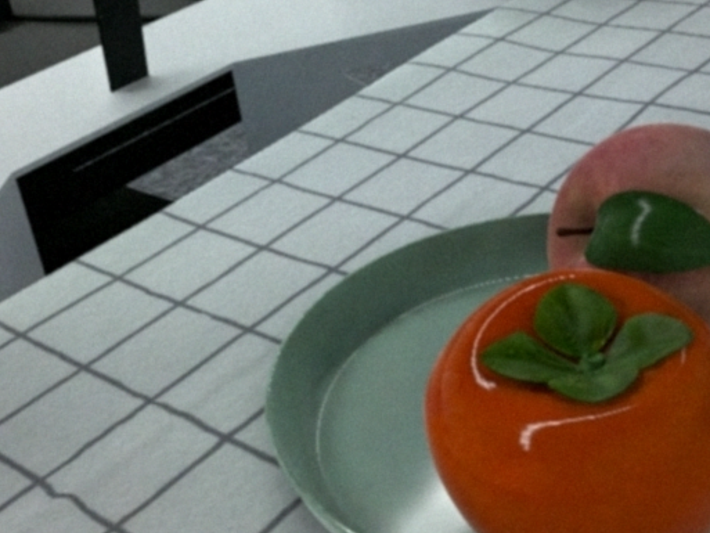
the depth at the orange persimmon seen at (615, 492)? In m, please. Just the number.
0.252
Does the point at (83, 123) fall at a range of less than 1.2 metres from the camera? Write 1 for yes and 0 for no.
1
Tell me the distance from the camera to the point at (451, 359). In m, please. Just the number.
0.290
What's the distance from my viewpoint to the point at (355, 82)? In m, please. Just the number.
0.716
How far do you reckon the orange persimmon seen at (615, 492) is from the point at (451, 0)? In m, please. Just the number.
0.535
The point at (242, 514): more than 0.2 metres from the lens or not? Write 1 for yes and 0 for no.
1
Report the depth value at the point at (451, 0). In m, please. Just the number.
0.736
